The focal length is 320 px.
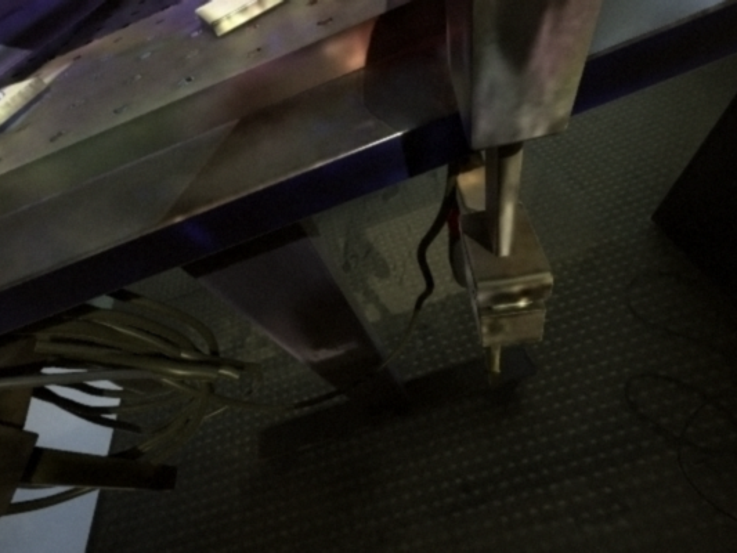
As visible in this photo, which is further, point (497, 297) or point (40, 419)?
point (40, 419)

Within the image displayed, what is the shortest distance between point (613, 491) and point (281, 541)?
64.3cm

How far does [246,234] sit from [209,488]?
89.2 centimetres

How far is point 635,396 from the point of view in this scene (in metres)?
0.65

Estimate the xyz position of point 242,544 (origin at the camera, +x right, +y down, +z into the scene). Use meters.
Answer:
(-0.267, 0.565, 0.665)

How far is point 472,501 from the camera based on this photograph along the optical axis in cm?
61.9

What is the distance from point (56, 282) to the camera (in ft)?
0.30

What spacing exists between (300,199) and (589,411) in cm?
78.8

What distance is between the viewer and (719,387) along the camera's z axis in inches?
24.74

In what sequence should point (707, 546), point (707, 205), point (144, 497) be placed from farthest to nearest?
point (144, 497) > point (707, 205) > point (707, 546)

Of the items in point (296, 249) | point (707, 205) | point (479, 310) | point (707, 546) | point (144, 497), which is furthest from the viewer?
point (144, 497)

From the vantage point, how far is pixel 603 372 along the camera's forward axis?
27.03 inches

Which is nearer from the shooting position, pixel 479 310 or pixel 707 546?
pixel 479 310

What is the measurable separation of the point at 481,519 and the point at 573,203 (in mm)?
836

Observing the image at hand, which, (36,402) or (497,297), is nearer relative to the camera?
(497,297)

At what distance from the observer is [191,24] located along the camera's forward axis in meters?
0.15

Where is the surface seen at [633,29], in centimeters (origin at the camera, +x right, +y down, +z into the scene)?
(6.7, -6.2, 8.2)

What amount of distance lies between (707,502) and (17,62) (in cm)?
98.0

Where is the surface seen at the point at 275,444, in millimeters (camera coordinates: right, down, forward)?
(-197, 354, 665)

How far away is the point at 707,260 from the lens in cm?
71.5

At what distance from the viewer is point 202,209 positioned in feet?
0.28

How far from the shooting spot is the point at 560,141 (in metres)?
1.08

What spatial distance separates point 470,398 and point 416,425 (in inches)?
5.28
